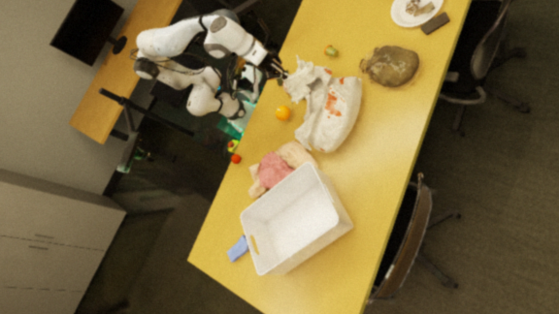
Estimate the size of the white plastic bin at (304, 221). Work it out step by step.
Actual span ~ 40.0 cm
Opposite edges: (249, 249), (335, 190)
Span in the image = sqrt((335 - 249)**2 + (249 - 190)**2) = 104 px
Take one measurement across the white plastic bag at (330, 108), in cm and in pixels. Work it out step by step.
Actual span ~ 32.5 cm
Opposite edges: (317, 150), (340, 77)
Span in the image = sqrt((340 - 317)**2 + (150 - 77)**2) = 77 px
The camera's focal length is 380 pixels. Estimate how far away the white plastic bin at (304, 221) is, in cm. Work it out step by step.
Depth = focal length * actual span / span in the image = 380 * 40.0 / 104 = 146.2 cm
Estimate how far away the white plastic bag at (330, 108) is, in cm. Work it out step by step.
Depth = focal length * actual span / span in the image = 380 * 32.5 / 77 = 160.4 cm
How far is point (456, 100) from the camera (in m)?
1.809
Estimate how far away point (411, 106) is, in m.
1.478
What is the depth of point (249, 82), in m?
2.071
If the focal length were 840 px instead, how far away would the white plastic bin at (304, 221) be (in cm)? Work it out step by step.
Depth = focal length * actual span / span in the image = 840 * 40.0 / 104 = 323.1 cm
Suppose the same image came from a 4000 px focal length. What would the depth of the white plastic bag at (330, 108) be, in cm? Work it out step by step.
Depth = focal length * actual span / span in the image = 4000 * 32.5 / 77 = 1688.3 cm
